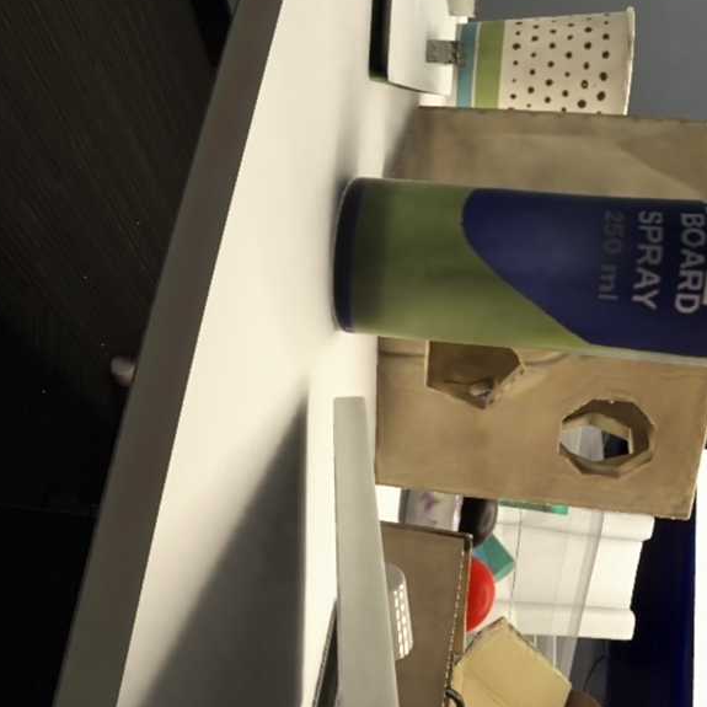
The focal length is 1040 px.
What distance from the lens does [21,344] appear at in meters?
1.791

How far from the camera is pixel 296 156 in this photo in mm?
256

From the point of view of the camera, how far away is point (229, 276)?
204 mm

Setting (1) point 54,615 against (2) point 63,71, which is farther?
(2) point 63,71

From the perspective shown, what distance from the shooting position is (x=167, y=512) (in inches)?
7.06

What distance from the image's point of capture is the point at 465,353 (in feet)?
1.878

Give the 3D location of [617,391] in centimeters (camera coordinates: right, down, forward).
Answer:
(11.0, 1.6, 43.9)

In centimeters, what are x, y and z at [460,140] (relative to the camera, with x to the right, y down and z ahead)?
(5.0, -9.9, 48.5)

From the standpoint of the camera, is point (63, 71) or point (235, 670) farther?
point (63, 71)

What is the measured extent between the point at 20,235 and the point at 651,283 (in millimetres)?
1597

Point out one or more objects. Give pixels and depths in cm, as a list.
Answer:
- whiteboard spray bottle [703, 257]: 30.1 cm

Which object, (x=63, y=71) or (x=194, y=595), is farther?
(x=63, y=71)

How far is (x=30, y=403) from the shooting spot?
184.7 centimetres

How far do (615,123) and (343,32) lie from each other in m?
0.241

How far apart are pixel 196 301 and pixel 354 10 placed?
162 mm

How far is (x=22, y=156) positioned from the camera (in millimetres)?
1730

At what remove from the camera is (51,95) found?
71.33 inches

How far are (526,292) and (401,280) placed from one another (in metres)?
0.037
